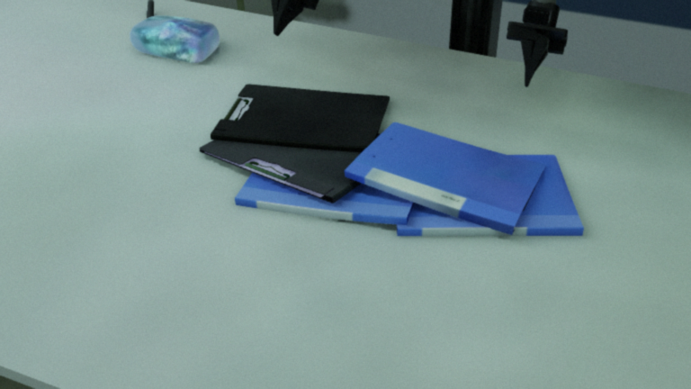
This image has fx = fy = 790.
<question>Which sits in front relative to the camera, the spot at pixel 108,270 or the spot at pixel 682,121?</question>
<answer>spot at pixel 108,270</answer>
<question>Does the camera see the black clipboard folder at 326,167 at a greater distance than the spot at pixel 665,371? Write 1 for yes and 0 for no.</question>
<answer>1</answer>
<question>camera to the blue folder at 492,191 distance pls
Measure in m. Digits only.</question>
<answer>1.38</answer>
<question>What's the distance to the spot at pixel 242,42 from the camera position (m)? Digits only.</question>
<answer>1.90</answer>
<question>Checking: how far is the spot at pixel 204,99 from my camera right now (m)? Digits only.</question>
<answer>1.69</answer>
